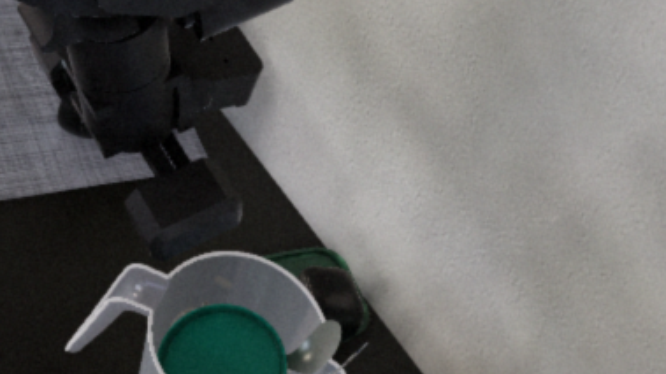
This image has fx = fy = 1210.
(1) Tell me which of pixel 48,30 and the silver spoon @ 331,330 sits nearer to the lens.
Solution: Pixel 48,30.
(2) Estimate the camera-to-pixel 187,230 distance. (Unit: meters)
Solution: 0.723 metres.
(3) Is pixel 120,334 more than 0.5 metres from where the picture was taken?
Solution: Yes.
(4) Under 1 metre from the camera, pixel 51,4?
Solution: Yes.
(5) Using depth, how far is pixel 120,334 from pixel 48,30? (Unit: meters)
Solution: 0.347 metres.
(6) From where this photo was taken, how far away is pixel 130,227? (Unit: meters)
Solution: 1.000 metres.
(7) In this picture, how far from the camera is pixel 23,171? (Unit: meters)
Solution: 1.002 metres.
